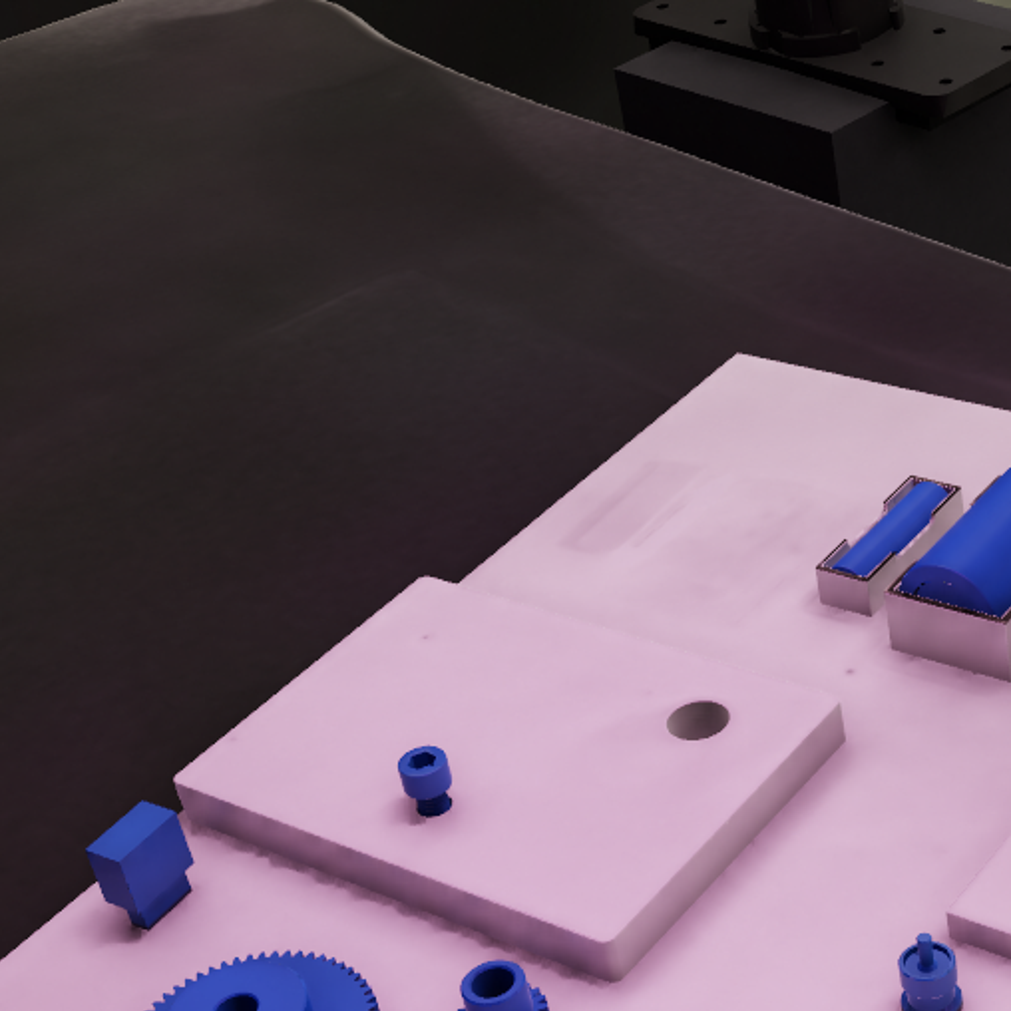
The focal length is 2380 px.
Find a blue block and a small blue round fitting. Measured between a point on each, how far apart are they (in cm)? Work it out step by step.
Blue block: pixel (130, 868), depth ≈ 60.0 cm
Small blue round fitting: pixel (924, 1002), depth ≈ 55.0 cm
Gap across the image ≈ 20.0 cm
Depth gap = 60.0 - 55.0 = 5.0 cm
Straight-line distance = √(gap across the image² + depth gap²) = √(20.0² + 5.0²) = 20.6 cm
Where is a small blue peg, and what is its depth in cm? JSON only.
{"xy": [428, 779], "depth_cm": 60.8}
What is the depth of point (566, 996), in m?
0.58
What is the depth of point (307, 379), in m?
0.87
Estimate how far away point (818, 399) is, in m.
0.80
